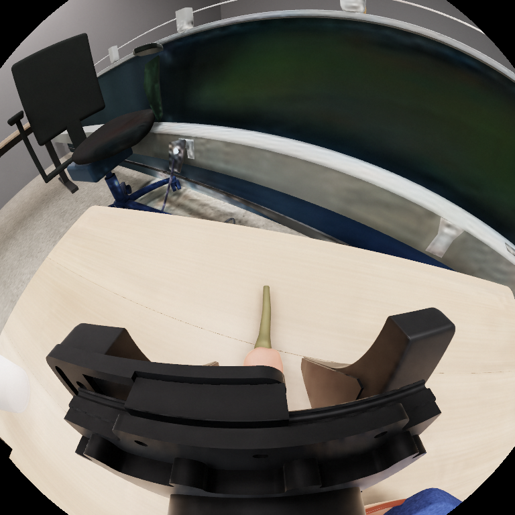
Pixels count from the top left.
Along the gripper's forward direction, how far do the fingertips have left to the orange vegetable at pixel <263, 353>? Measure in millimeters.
approx. 11 millimeters

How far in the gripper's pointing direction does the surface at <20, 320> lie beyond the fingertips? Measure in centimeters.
approx. 3.4 centimeters

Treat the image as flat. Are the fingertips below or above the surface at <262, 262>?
below

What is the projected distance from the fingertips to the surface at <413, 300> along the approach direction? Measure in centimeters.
approx. 6.0 centimeters

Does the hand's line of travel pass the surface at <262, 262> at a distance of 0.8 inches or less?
no

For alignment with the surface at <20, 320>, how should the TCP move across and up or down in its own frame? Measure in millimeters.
left: 360 millimeters, then down: 30 millimeters

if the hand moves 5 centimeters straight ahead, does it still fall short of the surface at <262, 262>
yes

